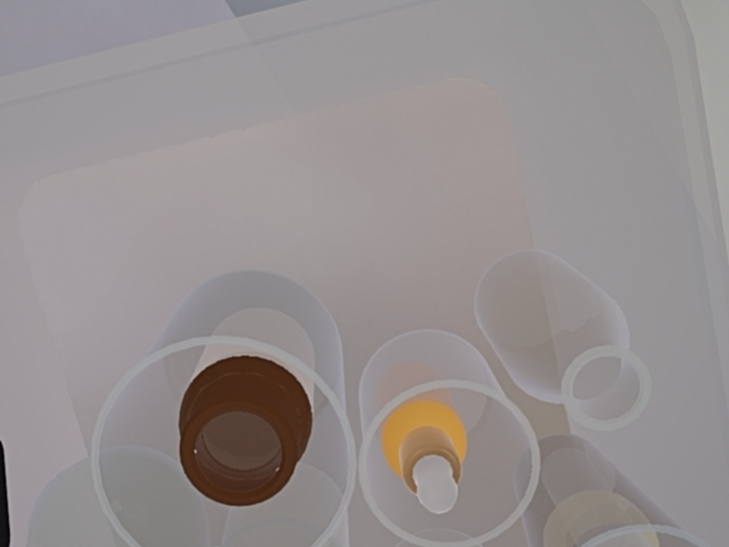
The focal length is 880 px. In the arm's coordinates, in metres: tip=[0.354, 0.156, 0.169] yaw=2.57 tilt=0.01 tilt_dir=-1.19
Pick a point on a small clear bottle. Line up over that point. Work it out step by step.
Small clear bottle: at (595, 380)
Going straight down, the gripper lands at: (345, 208)
Gap right in the image ≈ 0.080 m
Gap up in the image ≈ -0.049 m
Image right, in the arm's axes = (cos(yaw), sin(yaw)) = (cos(2.57), sin(2.57)) = (-0.841, 0.541)
Image up, in the arm's axes = (-sin(yaw), cos(yaw)) = (-0.541, -0.841)
Move = gap right · image right + gap up · image up = 0.080 · (-0.841, 0.541) + (-0.049) · (-0.541, -0.841) = (-0.041, 0.084) m
New position = tip + move = (0.354, 0.156) + (-0.041, 0.084) = (0.313, 0.240) m
Length of the move = √((-0.041)² + 0.084²) = 0.093 m
Lined up before the move (within 0.02 m)? 0.093 ≥ 0.02, so no
